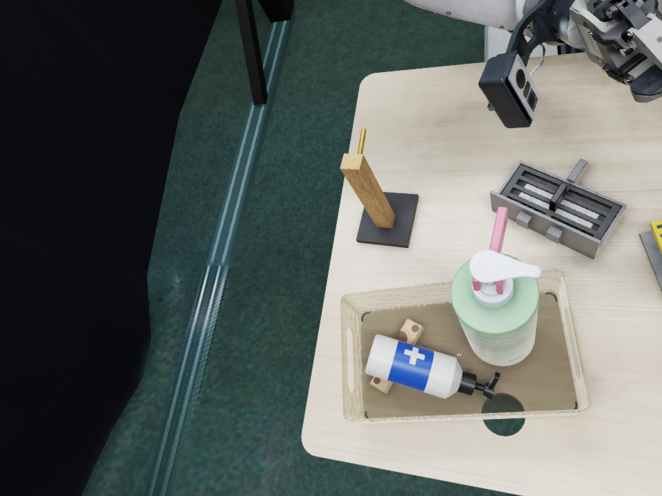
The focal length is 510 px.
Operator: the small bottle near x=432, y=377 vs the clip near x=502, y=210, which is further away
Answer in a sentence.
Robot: Seen from the camera, of the small bottle near x=432, y=377 and the clip near x=502, y=210 the further one is the small bottle.
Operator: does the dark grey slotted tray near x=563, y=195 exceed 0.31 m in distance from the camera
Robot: Yes.
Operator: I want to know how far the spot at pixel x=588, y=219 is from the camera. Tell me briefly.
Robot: The depth of the spot at pixel x=588, y=219 is 0.617 m.
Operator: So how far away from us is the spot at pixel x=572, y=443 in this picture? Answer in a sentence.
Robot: In this image, the depth of the spot at pixel x=572, y=443 is roughly 0.558 m.
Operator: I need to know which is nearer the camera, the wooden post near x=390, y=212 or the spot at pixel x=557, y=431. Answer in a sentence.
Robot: Of the wooden post near x=390, y=212 and the spot at pixel x=557, y=431, the lower depth value goes to the spot at pixel x=557, y=431.
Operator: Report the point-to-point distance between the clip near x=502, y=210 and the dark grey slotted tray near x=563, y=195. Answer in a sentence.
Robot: Measured point to point, the clip near x=502, y=210 and the dark grey slotted tray near x=563, y=195 are 0.234 m apart.
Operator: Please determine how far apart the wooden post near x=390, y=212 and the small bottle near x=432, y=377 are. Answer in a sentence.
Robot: The vector from the wooden post near x=390, y=212 to the small bottle near x=432, y=377 has a length of 0.235 m.
